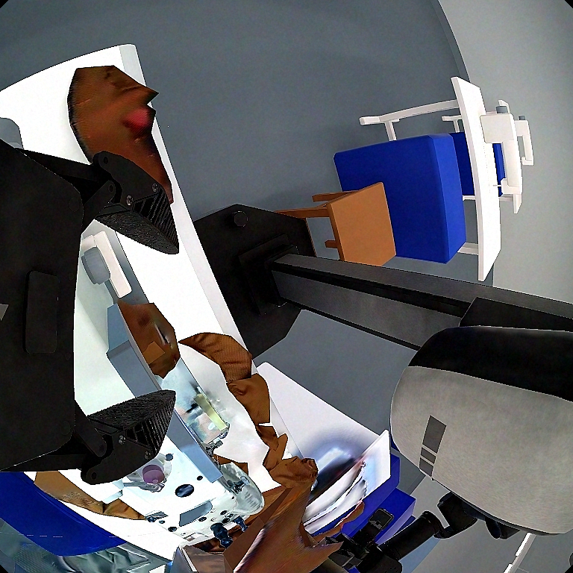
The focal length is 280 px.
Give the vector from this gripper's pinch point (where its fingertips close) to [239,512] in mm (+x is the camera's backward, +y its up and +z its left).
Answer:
(-74, -263, -16)

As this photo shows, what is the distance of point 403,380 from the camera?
0.310m

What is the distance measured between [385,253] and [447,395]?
1.026 meters

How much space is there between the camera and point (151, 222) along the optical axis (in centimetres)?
13.0

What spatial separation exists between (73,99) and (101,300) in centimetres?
29.3

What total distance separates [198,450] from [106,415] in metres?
0.158

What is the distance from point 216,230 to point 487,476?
36.27 inches

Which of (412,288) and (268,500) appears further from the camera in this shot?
(268,500)

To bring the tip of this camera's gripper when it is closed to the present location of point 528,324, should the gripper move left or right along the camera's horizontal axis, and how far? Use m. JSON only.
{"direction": "right", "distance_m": 0.428}

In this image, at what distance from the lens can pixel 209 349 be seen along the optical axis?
16.87 inches

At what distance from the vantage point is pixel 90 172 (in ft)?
0.283

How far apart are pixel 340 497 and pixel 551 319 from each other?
0.872 metres

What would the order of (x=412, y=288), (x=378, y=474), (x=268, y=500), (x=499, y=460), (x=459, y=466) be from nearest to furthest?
(x=499, y=460) < (x=459, y=466) < (x=412, y=288) < (x=268, y=500) < (x=378, y=474)

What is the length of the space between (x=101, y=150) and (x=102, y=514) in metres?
0.665

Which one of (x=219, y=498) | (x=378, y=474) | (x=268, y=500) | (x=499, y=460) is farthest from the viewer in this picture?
(x=378, y=474)

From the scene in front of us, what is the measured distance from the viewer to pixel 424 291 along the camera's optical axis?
488 mm

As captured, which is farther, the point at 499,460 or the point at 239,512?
the point at 239,512

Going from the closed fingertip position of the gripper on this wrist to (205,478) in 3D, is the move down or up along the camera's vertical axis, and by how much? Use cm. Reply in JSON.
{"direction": "down", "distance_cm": 18.5}

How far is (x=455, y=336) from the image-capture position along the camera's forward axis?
295 millimetres

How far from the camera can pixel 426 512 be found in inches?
19.88

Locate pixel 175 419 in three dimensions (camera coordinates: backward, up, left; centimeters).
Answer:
(-21.3, -11.9, 9.9)

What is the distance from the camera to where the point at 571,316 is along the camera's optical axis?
0.874 feet

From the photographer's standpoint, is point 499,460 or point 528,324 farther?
point 528,324

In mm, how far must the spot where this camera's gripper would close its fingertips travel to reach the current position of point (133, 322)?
221

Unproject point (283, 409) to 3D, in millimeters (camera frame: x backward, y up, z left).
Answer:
(-1123, -537, 15)

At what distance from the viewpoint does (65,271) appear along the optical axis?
0.204 ft

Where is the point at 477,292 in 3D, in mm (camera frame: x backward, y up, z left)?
(-422, -12, -350)
